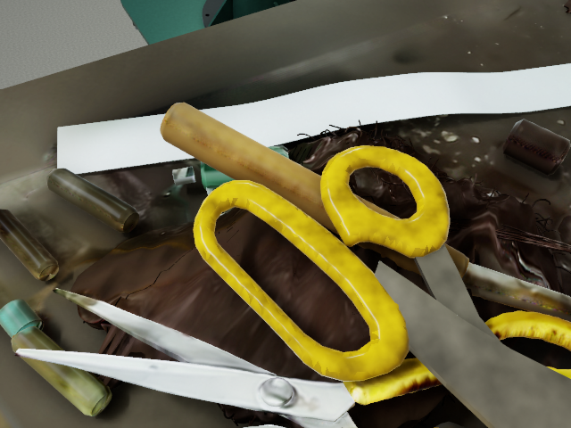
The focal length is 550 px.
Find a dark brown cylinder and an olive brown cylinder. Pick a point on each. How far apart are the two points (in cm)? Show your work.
Dark brown cylinder: at (548, 153), depth ≈ 32.8 cm
Olive brown cylinder: at (73, 189), depth ≈ 30.2 cm
Offset in the image plane ≈ 27.2 cm
Depth offset = 32.8 - 30.2 = 2.6 cm
Total distance = √(offset in the image plane² + depth offset²) = √(27.2² + 2.6²) = 27.3 cm
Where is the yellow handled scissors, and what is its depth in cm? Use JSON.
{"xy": [442, 334], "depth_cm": 20.7}
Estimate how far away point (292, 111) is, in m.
0.356
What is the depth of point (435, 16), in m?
0.432
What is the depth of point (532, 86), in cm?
38.7
